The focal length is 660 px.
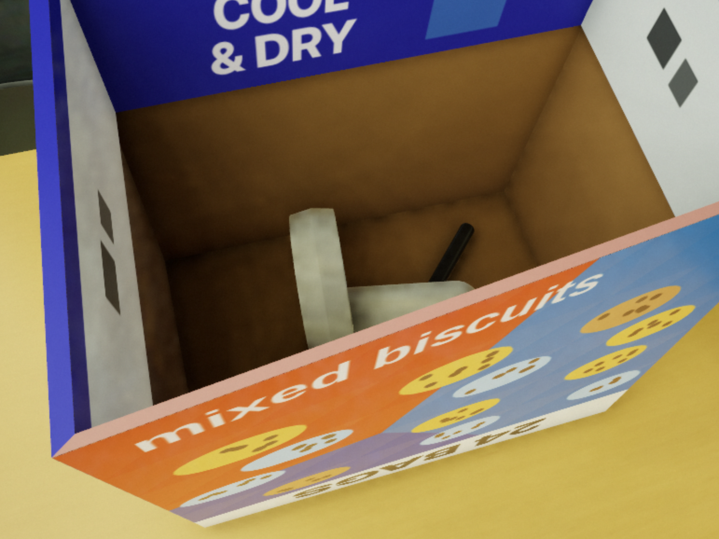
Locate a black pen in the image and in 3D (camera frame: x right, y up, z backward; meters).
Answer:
(463, 236), at (0.067, 0.021, -0.420)

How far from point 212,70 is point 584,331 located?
180 millimetres

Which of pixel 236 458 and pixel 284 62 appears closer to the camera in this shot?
pixel 236 458

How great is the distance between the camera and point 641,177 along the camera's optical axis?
30.3 centimetres

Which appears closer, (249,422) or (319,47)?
(249,422)

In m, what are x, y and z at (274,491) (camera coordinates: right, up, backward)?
(-0.039, -0.101, -0.304)

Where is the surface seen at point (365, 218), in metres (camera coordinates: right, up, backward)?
(0.004, 0.033, -0.430)

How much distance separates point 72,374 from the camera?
14.7 centimetres

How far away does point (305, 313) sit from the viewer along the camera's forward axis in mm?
324

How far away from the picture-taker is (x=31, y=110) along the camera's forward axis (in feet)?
5.378

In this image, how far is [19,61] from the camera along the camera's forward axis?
515mm

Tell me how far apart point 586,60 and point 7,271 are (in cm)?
34.9

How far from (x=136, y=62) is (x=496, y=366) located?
0.588ft

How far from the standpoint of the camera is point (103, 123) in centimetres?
24.5

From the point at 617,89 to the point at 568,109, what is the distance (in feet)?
0.166

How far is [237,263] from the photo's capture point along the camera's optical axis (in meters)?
0.411

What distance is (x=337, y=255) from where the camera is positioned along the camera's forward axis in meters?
0.326

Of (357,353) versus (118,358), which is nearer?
(357,353)
